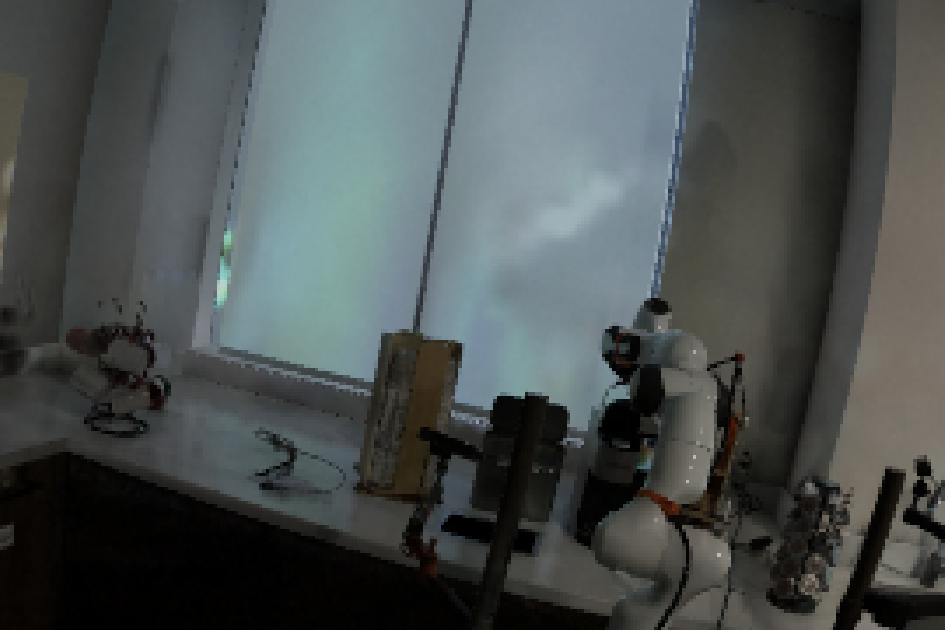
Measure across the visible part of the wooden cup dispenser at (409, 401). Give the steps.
Real size ~ 47.9 cm
Edges: (389, 500), (424, 336)
Size in the image = sqrt((424 - 389)**2 + (500 - 336)**2) = 168 px
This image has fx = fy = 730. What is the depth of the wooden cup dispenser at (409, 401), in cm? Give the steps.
Distance = focal length * real size / size in the image = 730 * 47.9 / 168 = 208.1 cm
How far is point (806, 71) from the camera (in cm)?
222.8
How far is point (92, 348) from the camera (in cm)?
216.9
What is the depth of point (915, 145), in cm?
176.9
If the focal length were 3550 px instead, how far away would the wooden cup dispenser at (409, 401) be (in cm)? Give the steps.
Distance = focal length * real size / size in the image = 3550 * 47.9 / 168 = 1012.2 cm
